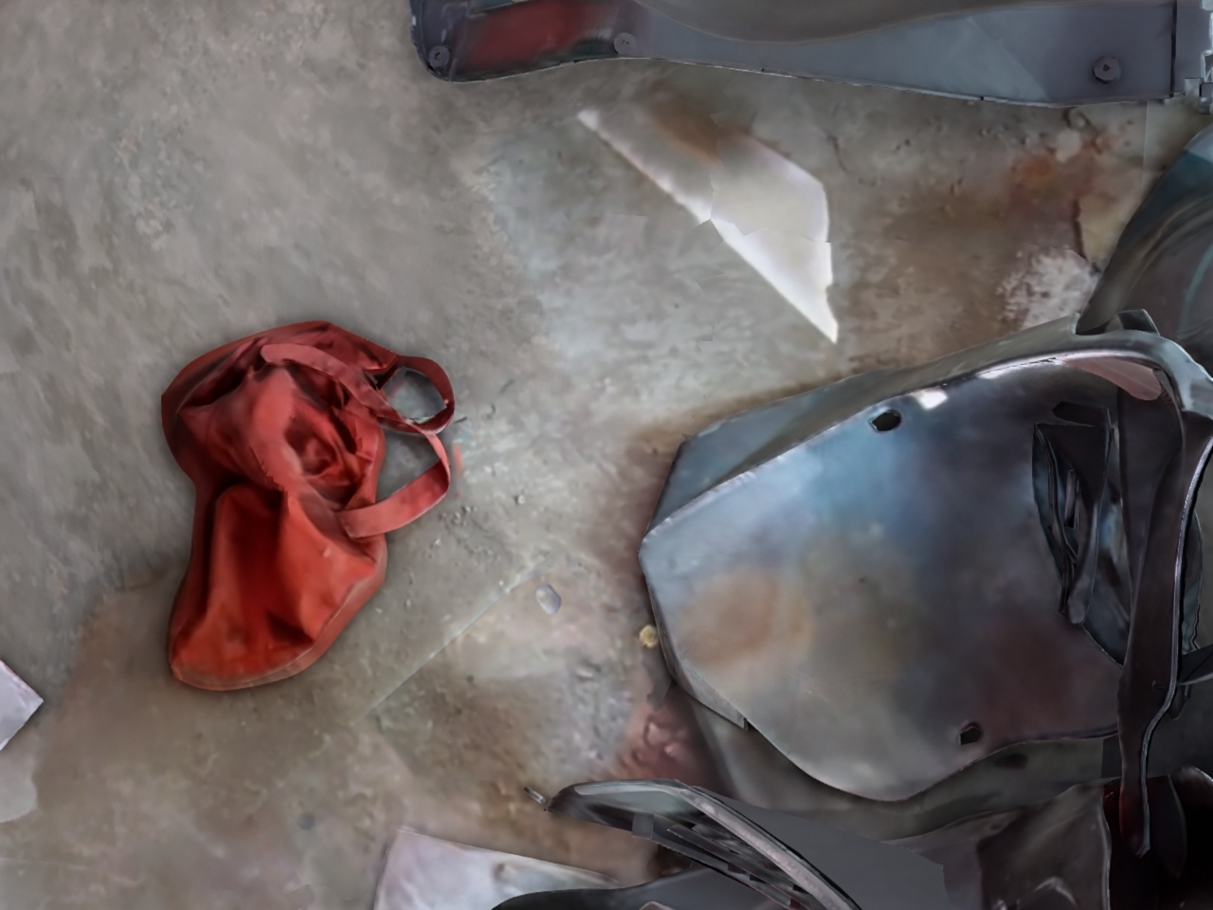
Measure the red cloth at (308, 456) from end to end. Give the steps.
Physical span ≈ 24.4 cm
Edges: (306, 321), (312, 663)
Apparent span = √((312 − 306)² + (663 − 321)²) = 342 px
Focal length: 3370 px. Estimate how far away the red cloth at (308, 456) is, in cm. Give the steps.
Distance = focal length × physical span / apparent span = 3370 × 24.4 / 342 = 240.4 cm
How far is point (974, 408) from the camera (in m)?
2.325
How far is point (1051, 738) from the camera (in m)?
2.284
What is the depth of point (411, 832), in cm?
238.0
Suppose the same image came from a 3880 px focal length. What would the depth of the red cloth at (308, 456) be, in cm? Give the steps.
Distance = focal length × physical span / apparent span = 3880 × 24.4 / 342 = 276.8 cm
